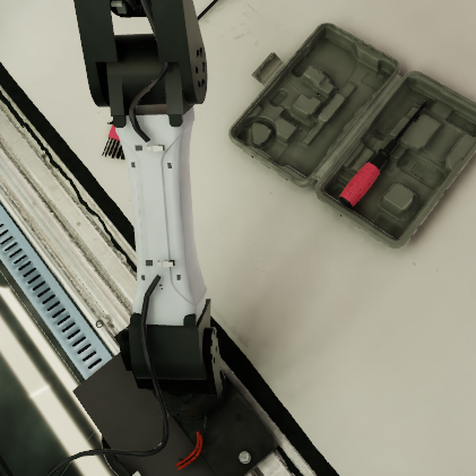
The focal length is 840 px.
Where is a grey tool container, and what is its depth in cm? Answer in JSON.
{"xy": [285, 130], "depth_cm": 99.7}
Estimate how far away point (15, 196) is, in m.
1.036
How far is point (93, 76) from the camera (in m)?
0.704
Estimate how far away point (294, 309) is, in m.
0.916
